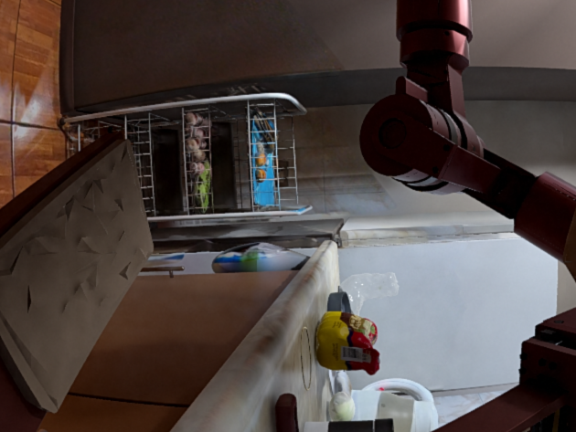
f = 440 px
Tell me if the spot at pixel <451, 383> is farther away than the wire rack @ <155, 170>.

Nope

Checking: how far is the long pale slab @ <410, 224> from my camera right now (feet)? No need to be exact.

4

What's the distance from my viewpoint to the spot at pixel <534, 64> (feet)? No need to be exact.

3

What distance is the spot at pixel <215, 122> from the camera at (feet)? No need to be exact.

5

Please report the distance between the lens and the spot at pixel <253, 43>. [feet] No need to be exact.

4

